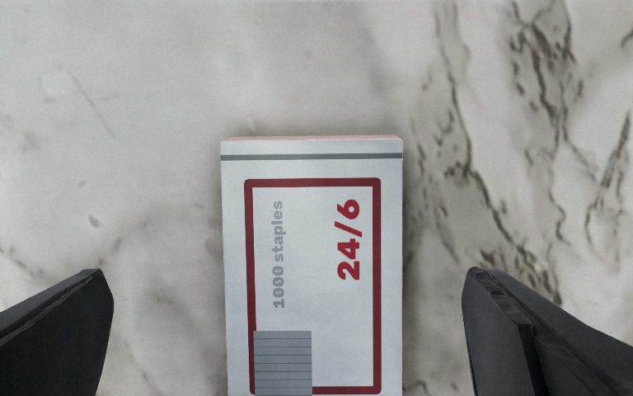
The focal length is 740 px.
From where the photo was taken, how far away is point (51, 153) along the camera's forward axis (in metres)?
0.16

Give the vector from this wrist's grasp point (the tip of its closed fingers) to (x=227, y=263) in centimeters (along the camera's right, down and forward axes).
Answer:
(-1.3, 0.1, 0.8)

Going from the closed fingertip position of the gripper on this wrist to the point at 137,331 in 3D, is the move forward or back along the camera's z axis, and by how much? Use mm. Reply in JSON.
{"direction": "forward", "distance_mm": 26}

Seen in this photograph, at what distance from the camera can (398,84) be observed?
6.30 inches

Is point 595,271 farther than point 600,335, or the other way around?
point 595,271

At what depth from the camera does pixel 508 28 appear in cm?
15.8

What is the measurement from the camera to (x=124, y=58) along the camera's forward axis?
0.16m

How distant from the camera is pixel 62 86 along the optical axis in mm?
162

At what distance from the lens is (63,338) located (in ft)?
0.41

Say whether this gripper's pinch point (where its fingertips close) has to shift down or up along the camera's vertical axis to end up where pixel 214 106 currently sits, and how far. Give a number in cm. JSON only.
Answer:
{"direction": "up", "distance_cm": 3.2}

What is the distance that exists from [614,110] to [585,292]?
4.0 centimetres

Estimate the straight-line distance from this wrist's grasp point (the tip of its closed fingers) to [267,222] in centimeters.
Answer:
1.1

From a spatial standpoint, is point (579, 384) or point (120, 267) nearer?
point (579, 384)

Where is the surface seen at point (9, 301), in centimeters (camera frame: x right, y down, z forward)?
(-7.0, 2.4, 16.9)

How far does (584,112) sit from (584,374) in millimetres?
83

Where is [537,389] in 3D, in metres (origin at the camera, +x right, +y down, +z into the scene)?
(0.030, 0.026, 0.102)

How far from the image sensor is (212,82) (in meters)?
0.16

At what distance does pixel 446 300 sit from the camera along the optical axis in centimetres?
16.7

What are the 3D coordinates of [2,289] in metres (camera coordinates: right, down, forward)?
(-0.071, 0.021, 0.169)

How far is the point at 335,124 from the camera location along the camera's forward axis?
16.2 centimetres

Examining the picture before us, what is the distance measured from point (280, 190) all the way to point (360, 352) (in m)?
0.04

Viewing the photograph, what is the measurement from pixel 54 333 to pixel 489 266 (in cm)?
9.3

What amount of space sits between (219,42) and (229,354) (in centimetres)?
6.6
